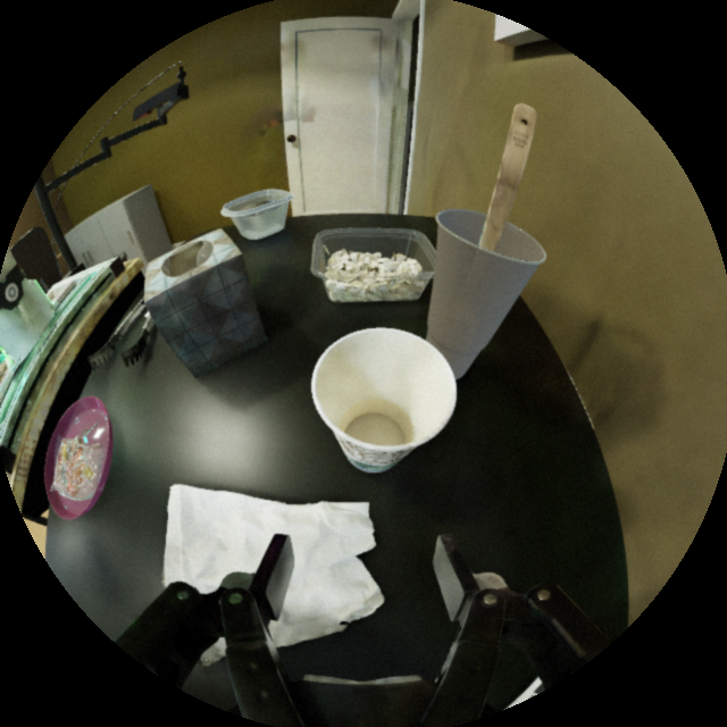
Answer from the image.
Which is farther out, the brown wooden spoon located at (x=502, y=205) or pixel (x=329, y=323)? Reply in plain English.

Pixel (x=329, y=323), by depth.

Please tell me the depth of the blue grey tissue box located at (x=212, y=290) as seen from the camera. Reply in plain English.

About 22.5 centimetres from the camera.

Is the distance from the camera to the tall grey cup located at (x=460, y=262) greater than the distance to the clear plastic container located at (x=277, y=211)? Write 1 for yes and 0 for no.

0

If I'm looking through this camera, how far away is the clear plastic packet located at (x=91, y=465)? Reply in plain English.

Close to 16.9 centimetres.

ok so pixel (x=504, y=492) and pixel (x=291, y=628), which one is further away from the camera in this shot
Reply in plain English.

The farther one is pixel (x=504, y=492).

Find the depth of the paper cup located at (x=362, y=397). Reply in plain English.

That's 23.3 centimetres.

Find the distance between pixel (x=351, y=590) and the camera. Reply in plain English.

15.3 centimetres or so.

